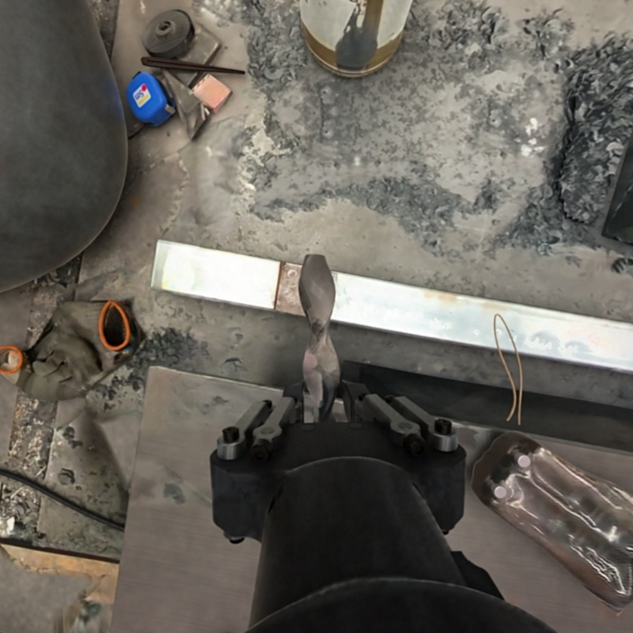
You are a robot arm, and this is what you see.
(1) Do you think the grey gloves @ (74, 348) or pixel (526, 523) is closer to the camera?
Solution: Pretty sure it's pixel (526, 523).
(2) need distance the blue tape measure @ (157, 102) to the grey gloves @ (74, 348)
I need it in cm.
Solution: About 39.1 cm, straight-line.
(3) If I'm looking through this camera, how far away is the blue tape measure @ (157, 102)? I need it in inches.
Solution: Depth: 19.0 in.
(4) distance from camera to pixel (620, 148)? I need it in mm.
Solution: The camera is 496 mm from pixel (620, 148).
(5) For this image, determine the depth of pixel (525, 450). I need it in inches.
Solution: Close to 10.1 in.
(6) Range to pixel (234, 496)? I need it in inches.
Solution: Looks like 4.2 in.
